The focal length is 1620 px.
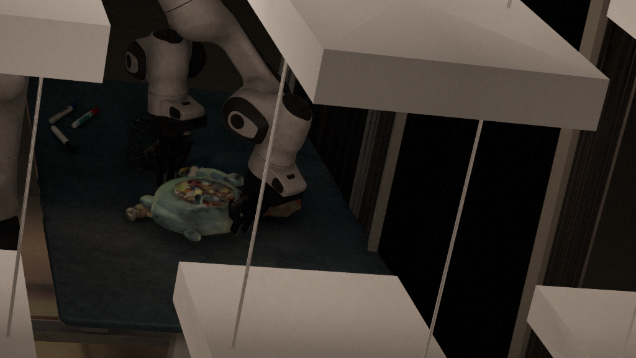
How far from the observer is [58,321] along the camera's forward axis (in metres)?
4.539

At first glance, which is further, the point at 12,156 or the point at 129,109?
the point at 129,109

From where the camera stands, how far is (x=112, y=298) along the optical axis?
3197 millimetres

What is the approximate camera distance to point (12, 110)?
10.820ft

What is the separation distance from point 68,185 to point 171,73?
0.406m

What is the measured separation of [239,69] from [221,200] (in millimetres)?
298

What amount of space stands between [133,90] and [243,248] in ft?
3.150

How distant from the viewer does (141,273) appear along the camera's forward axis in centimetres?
332.1

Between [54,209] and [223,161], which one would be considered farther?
[223,161]

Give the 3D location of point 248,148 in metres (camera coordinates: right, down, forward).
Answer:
(-0.176, -0.078, 4.100)

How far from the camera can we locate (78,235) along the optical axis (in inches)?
135.25

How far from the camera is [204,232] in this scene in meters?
3.421

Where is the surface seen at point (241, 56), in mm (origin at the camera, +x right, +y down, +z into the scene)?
(-158, -254, 3359)

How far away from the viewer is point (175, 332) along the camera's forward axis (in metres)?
3.142

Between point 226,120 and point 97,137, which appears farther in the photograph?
point 97,137

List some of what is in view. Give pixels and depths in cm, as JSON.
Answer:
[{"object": "black mesh pen holder", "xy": [138, 165], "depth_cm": 385.1}, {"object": "toy", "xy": [176, 197], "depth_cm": 346.7}]

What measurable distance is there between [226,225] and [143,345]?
1.218 metres

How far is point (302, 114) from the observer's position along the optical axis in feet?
10.686
